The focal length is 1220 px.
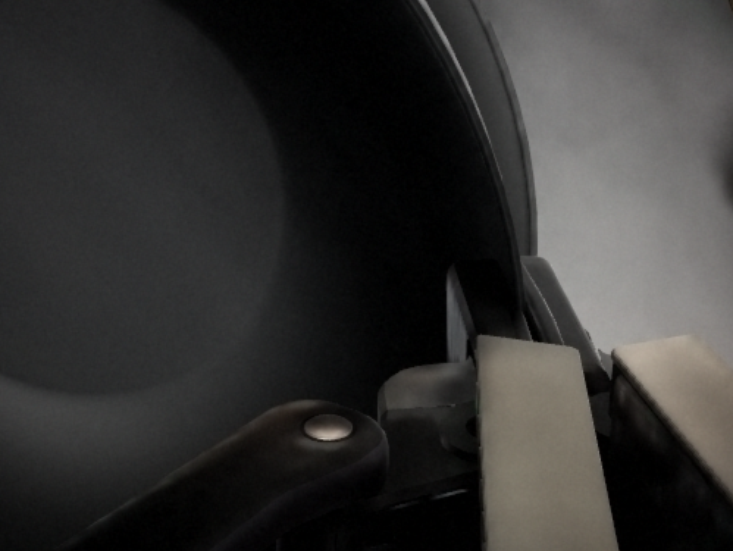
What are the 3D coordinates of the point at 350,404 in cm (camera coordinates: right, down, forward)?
(-0.3, 2.3, 22.0)

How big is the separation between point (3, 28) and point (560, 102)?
0.108 m

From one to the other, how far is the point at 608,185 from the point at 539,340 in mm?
113

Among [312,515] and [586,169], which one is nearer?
[312,515]

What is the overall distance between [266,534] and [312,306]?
117 millimetres

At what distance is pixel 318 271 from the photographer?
0.732 feet

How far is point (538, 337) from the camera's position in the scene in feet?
0.480

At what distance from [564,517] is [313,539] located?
3.4 cm

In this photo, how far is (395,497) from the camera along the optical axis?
0.121 metres

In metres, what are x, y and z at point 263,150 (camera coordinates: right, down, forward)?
(-0.018, -0.022, 0.218)

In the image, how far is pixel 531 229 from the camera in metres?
0.185

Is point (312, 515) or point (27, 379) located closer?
point (312, 515)

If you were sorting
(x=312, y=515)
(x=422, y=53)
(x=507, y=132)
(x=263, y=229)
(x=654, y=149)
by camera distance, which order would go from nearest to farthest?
1. (x=312, y=515)
2. (x=422, y=53)
3. (x=507, y=132)
4. (x=263, y=229)
5. (x=654, y=149)

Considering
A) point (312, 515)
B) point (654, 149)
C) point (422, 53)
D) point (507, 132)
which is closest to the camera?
point (312, 515)

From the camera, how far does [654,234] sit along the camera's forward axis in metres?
0.255

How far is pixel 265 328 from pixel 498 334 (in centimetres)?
9.2

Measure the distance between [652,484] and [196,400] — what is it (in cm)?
13.9

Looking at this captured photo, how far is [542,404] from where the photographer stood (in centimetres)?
11.0

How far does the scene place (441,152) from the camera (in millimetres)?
186

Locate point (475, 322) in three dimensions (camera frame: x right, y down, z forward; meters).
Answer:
(0.013, 0.006, 0.149)

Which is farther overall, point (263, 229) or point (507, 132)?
point (263, 229)

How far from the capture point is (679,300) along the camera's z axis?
0.260 m

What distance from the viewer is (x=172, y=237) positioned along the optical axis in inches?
8.94
